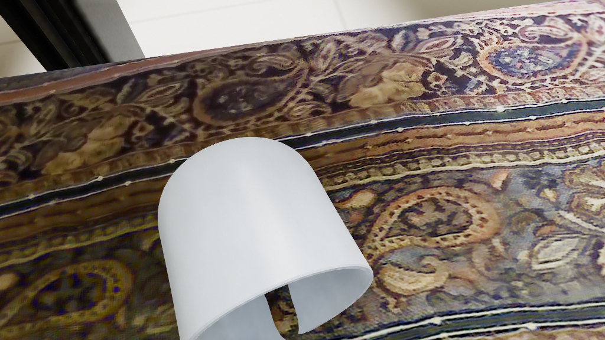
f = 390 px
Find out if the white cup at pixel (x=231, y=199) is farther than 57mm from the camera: Yep
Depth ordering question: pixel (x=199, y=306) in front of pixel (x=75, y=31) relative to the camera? Yep
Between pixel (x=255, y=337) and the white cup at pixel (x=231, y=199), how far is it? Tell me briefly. Roughly 71mm in a straight line.
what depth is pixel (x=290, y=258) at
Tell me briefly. Roughly 116mm from the viewpoint.
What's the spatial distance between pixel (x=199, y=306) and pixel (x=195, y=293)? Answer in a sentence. It comes to 4mm.
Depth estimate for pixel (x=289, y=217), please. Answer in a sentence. I'd say 126mm.
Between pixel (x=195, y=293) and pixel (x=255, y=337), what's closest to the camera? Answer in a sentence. It looks like pixel (x=195, y=293) is nearer.
